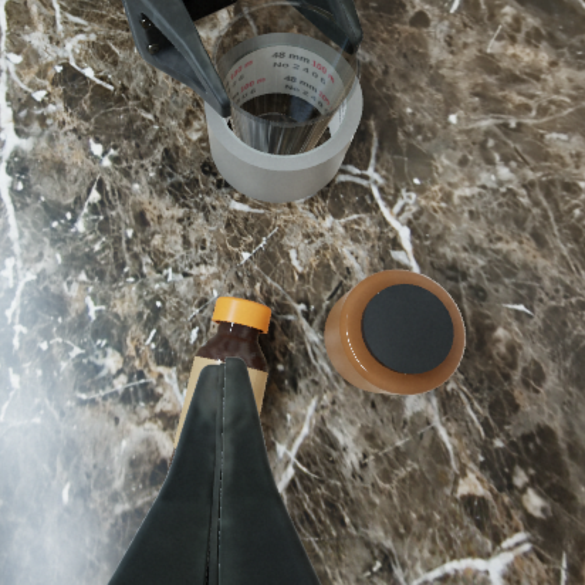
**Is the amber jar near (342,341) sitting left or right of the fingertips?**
right

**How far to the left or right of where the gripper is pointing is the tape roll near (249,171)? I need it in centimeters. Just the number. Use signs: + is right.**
+1.1

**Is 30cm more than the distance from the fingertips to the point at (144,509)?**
Yes

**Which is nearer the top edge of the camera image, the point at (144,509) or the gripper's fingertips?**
The gripper's fingertips

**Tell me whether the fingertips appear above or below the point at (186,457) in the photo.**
Above

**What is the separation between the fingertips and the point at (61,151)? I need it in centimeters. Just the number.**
26.8

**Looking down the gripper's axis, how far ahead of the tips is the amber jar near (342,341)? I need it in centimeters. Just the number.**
8.2

